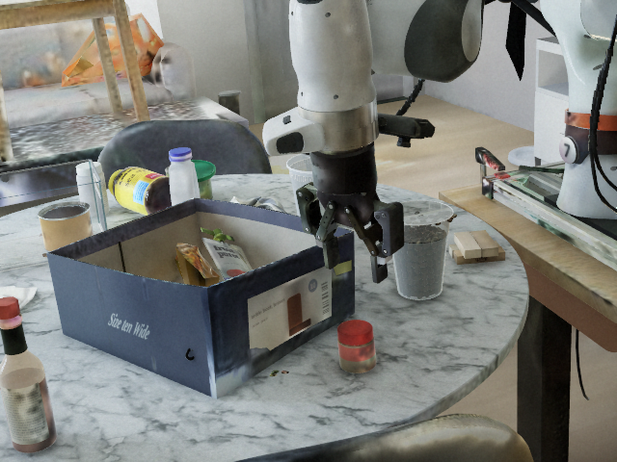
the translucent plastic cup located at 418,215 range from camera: 1279mm
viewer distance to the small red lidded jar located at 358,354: 1114mm
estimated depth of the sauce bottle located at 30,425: 999mm
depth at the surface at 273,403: 1077mm
